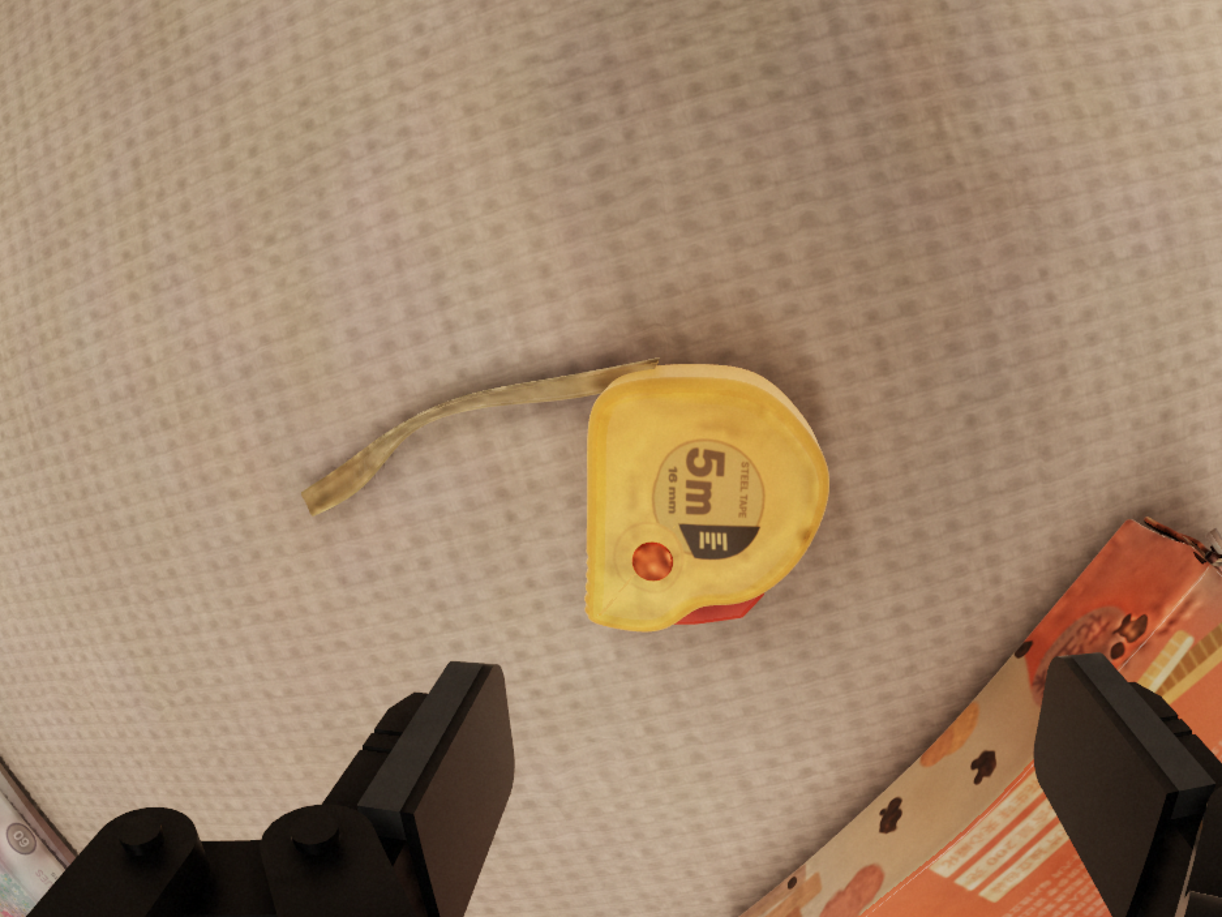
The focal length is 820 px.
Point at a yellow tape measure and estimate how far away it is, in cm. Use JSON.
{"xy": [736, 498], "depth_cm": 21.4}
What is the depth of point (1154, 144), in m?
0.23
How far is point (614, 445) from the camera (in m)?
0.21
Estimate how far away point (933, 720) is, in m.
0.27
